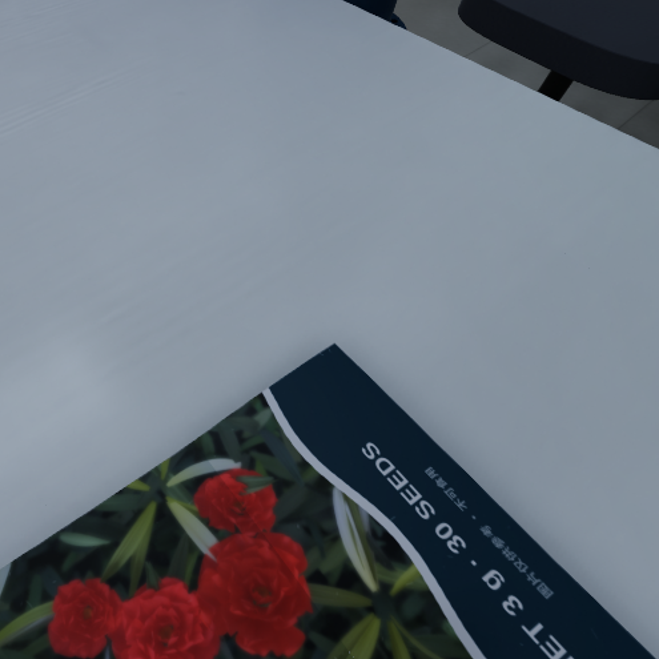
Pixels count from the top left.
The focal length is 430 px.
* **the spot at (121, 475) distance from viewpoint:** 0.098 metres
* **measured depth of the spot at (199, 650):** 0.080 metres
* **the spot at (92, 441) depth:** 0.101 metres
* **depth at the spot at (173, 345):** 0.127 metres
* **the spot at (92, 441) / the spot at (12, 17) distance:** 0.266 metres
* **the spot at (127, 401) depth from viewpoint:** 0.111 metres
* **estimated 3D distance, the spot at (127, 401) to the spot at (188, 402):** 0.018 metres
* **estimated depth of the spot at (188, 402):** 0.117 metres
